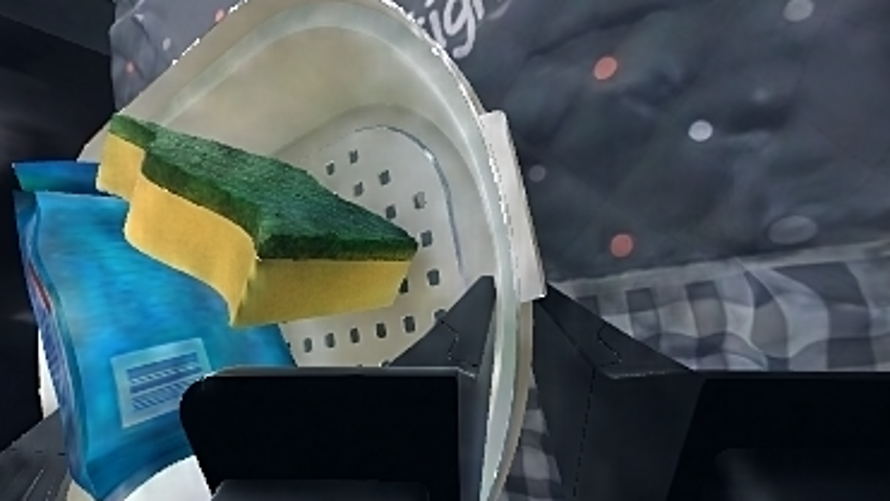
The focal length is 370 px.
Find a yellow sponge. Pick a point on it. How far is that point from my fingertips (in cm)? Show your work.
Where the fingertips would meet: pixel (505, 294), depth ≈ 11.1 cm
Yellow sponge: pixel (226, 236), depth ≈ 10.7 cm
Forward = object depth − fingertip depth = 10.7 − 11.1 = -0.4 cm
Right of the fingertips ≈ -8.0 cm
Down from the fingertips ≈ -1.7 cm
Distance = √(forward² + right² + down²) = √((-0.4)² + (-8.0)² + (-1.7)²) = 8.2 cm
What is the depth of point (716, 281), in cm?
13.6
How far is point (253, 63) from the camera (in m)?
0.16
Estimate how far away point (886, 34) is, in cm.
11.7
